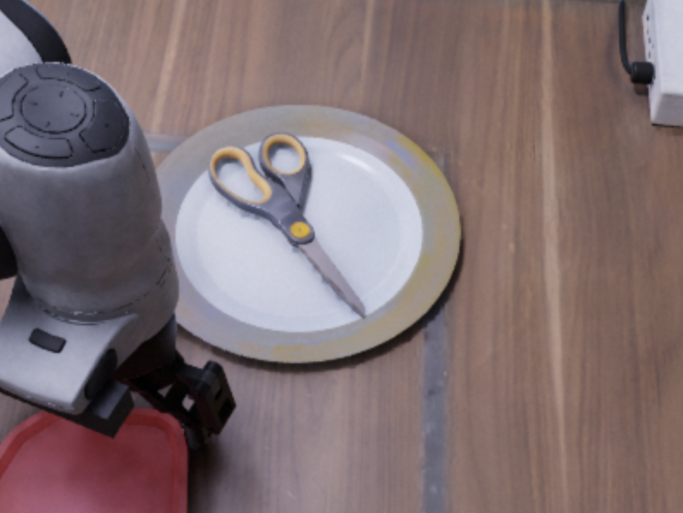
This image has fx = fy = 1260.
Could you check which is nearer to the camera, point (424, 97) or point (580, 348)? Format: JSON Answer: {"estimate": "point (580, 348)"}
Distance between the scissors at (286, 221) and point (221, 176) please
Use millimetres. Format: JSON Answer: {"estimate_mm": 82}
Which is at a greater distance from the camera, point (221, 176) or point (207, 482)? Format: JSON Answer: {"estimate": "point (221, 176)"}
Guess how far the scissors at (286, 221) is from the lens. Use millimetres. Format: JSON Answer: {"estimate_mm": 1054}
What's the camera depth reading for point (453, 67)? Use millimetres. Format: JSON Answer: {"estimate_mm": 1179}
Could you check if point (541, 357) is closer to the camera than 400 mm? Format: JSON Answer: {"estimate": false}
